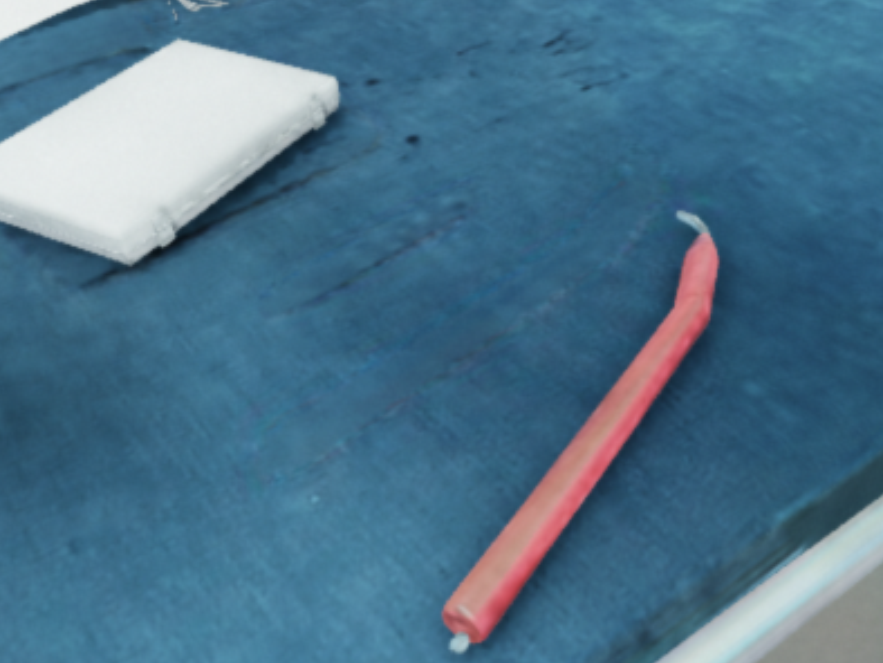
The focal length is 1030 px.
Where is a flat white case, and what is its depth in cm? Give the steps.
Location: (104, 155)
Edges: (24, 228), (299, 67)
Apparent size = √((299 − 24)² + (228 − 67)²) = 319 px
True size ≈ 14.2 cm
Distance = focal length × true size / apparent size = 1030 × 14.2 / 319 = 45.8 cm
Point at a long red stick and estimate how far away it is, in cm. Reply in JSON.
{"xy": [695, 283], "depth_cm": 36.6}
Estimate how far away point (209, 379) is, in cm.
35.2
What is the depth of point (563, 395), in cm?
34.4
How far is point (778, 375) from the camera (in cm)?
35.0
